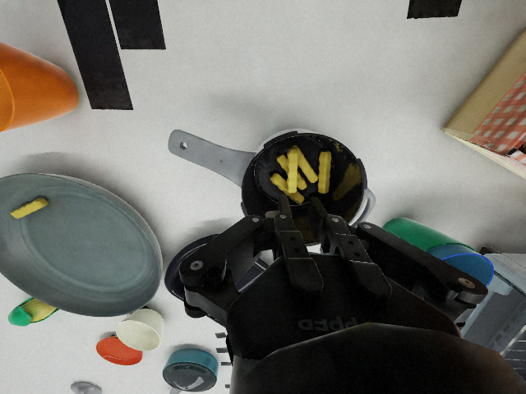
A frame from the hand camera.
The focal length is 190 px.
With respect to the fingers, the yellow french fry @ (16,213) is located on the left.
The scene depth at the yellow french fry @ (16,213) is 26.6 centimeters.
Measured against the claw, the cream bowl @ (149,323) lies left.
